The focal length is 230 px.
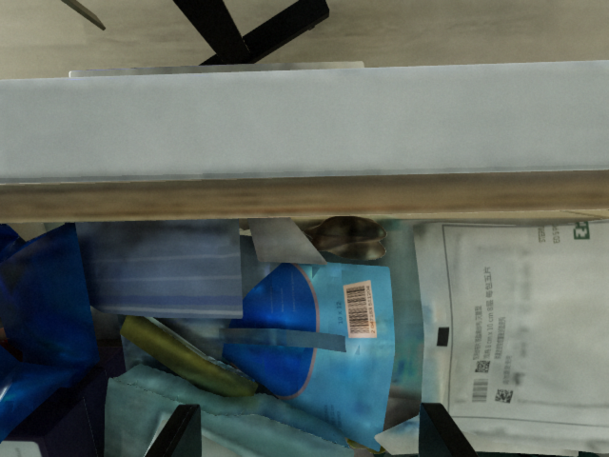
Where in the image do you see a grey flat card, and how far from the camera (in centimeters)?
(271, 236), 12.3 centimeters

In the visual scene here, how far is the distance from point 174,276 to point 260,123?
104 millimetres

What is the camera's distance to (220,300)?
114 mm

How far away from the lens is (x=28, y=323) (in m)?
0.14

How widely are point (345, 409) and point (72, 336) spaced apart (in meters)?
0.17

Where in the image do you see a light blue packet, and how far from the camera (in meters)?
[331, 319], 0.128 meters

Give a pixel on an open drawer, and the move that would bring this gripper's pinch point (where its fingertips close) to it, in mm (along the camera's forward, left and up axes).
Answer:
[549,159], offset (-44, -47, 83)

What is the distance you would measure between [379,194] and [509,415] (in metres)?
0.15

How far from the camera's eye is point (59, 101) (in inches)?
1.79

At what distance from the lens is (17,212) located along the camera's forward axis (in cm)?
8.1

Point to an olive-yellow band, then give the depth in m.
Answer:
(168, 342), 0.148 m

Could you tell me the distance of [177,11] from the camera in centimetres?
74.8

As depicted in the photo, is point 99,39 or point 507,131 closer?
point 507,131

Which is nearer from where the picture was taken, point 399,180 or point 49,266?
point 399,180

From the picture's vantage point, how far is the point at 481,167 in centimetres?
4.7

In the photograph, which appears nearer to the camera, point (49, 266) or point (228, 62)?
point (49, 266)

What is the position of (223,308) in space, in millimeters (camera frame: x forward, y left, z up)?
(115, 40, -40)

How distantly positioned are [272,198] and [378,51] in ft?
3.06

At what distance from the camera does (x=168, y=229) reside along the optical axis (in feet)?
0.38

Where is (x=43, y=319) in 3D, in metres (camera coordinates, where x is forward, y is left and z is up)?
(0.142, 0.159, -0.055)

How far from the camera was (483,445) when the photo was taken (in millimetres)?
127
